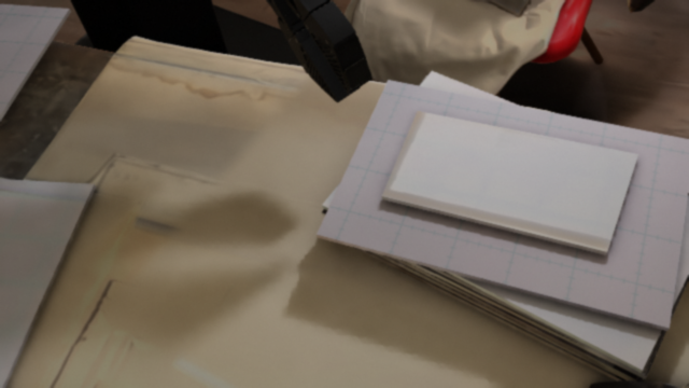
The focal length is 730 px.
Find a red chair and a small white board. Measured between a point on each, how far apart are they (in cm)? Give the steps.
Red chair: at (565, 25), depth ~ 121.4 cm
Small white board: at (446, 149), depth ~ 68.0 cm
Offset in the image plane ~ 36.4 cm
Depth offset = 121.4 - 68.0 = 53.4 cm
Distance = sqrt(offset in the image plane**2 + depth offset**2) = sqrt(36.4**2 + 53.4**2) = 64.6 cm
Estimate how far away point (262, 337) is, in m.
0.646
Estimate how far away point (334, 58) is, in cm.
63.2
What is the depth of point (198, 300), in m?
0.675
